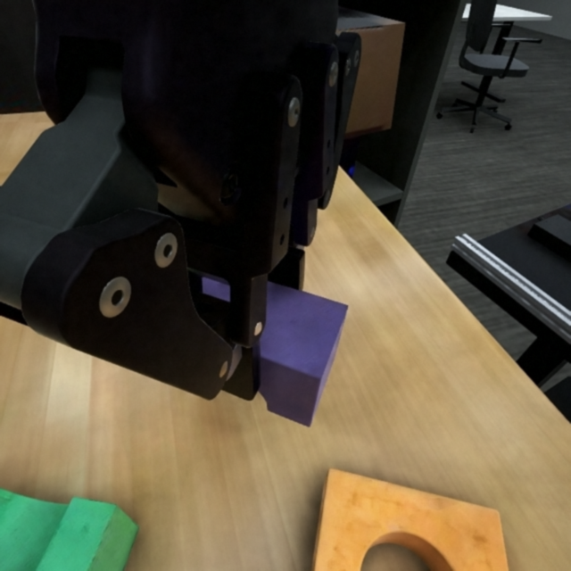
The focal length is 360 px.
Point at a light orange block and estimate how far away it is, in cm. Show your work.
Position in the image: (446, 535)
Edge pixels: (318, 519), (500, 519)
Span in the image = 500 - 318 = 182 px
Physical span ≈ 7.7 cm
Depth = focal length × physical span / span in the image = 360 × 7.7 / 182 = 15.2 cm
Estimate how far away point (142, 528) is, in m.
0.163
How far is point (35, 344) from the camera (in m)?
0.230
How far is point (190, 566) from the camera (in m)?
0.154
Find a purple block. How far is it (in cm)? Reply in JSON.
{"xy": [306, 346], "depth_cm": 12.6}
